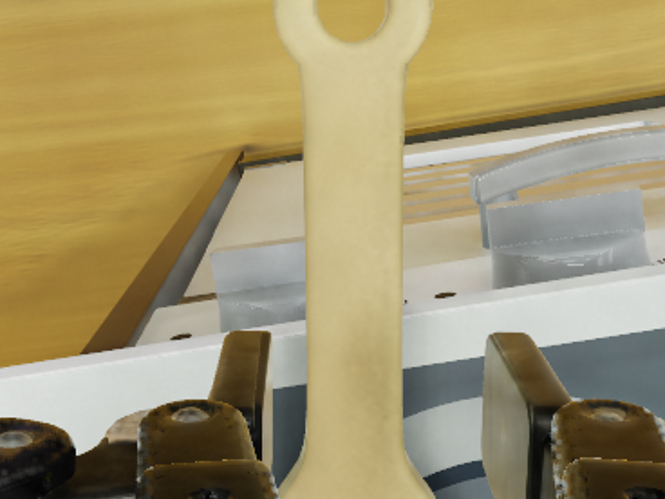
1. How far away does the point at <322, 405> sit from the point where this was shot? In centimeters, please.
about 18.9cm
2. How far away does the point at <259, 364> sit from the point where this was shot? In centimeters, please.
about 13.5cm
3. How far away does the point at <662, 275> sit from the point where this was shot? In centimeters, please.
about 19.7cm
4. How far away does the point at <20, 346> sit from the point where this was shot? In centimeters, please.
about 72.3cm
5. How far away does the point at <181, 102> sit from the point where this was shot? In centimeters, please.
about 68.9cm
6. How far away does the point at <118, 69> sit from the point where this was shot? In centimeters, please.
about 68.4cm
